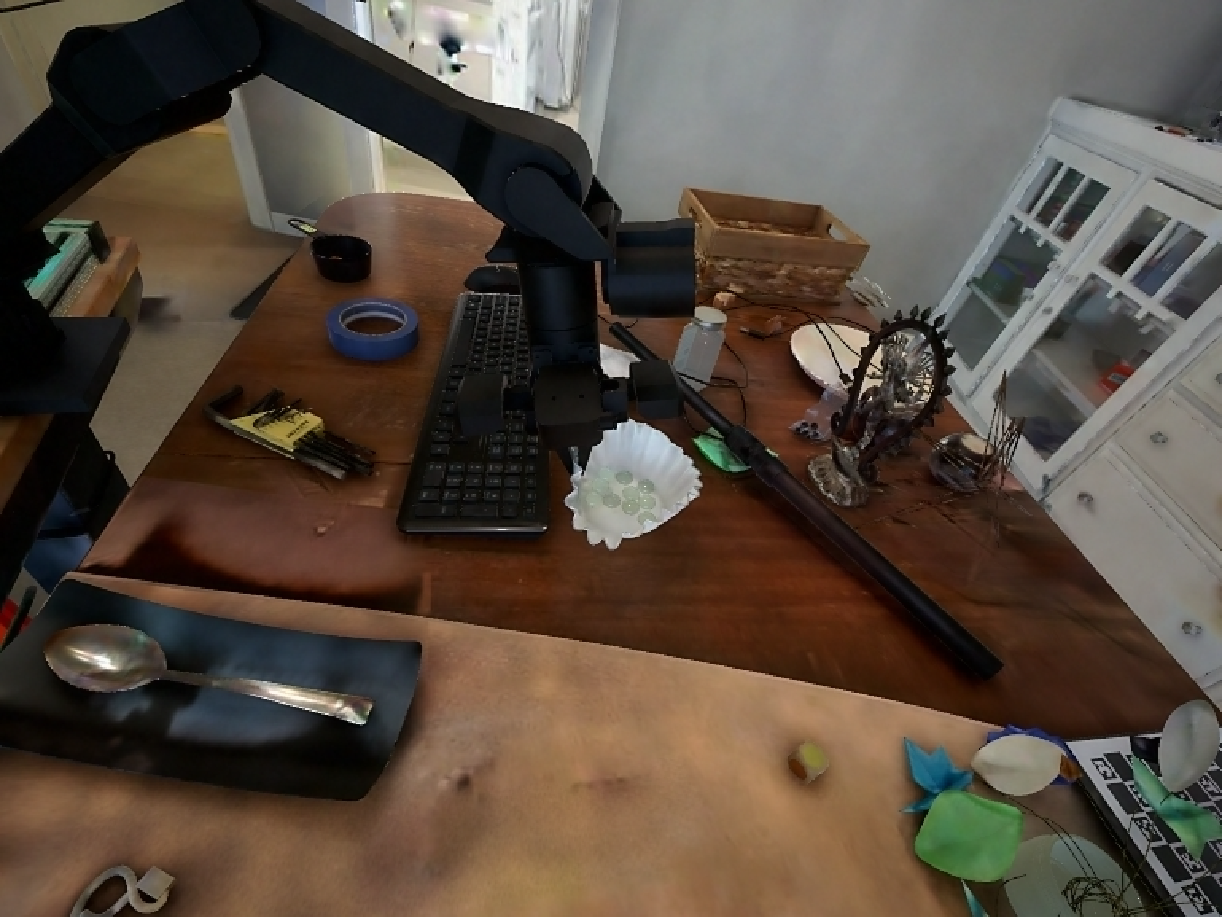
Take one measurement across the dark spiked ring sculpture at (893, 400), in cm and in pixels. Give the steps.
Actual size ≈ 21.7 cm
Opposite edges: (846, 506), (928, 323)
Size in the image = sqrt((928 - 846)^2 + (506 - 323)^2) = 201 px
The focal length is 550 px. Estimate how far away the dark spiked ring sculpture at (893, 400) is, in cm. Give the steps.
Distance = focal length * actual size / size in the image = 550 * 21.7 / 201 = 59.4 cm
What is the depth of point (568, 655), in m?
0.445
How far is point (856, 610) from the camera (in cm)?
53.7
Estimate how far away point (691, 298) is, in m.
0.377
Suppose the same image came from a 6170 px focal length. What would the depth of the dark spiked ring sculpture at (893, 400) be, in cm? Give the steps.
Distance = focal length * actual size / size in the image = 6170 * 21.7 / 201 = 666.1 cm
